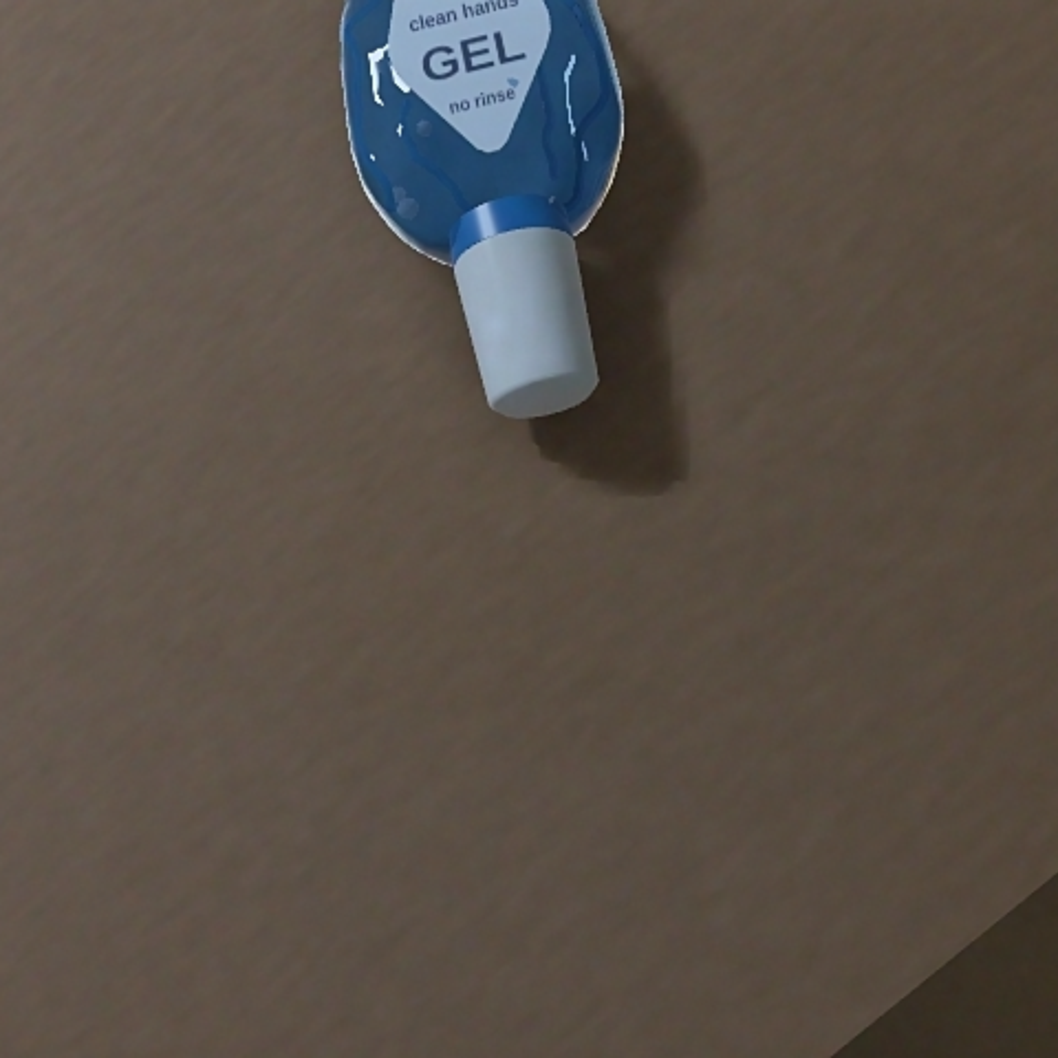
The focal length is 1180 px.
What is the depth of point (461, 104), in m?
0.126
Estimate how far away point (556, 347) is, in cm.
12.1
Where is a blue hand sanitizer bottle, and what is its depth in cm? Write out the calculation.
Position in the image: (461, 124)
Opposite edges: (348, 134), (623, 134)
Apparent size = 623 - 348 = 275 px
Actual size: about 3.0 cm
Distance from the camera = focal length * actual size / apparent size = 1180 * 3.0 / 275 = 12.9 cm
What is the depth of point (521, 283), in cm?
12.3
